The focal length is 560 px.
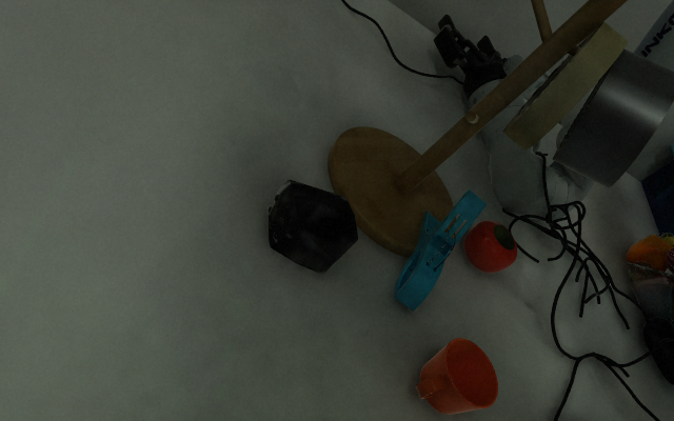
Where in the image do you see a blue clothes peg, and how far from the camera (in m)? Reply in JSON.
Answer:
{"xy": [435, 253], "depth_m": 0.518}

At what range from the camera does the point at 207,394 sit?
361 mm

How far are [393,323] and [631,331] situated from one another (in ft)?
1.371

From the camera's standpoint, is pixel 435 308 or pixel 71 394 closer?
pixel 71 394

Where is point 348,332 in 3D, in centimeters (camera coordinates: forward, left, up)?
(45.7, -0.9, -10.0)

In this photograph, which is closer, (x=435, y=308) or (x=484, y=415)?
(x=484, y=415)

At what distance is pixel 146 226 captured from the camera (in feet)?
1.328

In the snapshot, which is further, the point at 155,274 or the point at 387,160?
the point at 387,160

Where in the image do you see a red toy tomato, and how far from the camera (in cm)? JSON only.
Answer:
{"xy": [499, 247], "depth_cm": 57.8}

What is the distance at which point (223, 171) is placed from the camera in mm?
479

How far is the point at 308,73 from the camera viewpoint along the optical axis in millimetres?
638

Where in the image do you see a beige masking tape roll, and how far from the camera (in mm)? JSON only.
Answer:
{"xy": [559, 84], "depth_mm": 416}

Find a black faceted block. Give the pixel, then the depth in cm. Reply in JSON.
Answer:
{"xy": [318, 219], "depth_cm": 44.5}

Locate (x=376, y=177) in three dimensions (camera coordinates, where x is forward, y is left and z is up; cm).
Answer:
(57.3, -4.1, 3.4)

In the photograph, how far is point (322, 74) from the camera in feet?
2.148

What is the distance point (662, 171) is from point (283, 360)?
93.6cm

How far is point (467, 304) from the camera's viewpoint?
56.6 cm

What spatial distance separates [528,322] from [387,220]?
8.15 inches

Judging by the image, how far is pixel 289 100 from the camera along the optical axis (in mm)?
588

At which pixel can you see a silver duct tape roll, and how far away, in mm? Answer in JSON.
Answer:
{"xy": [615, 125], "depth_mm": 412}

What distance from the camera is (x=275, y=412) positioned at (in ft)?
1.249

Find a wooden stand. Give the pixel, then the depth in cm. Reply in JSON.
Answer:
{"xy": [394, 169], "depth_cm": 59.9}

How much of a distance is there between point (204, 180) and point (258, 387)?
175mm
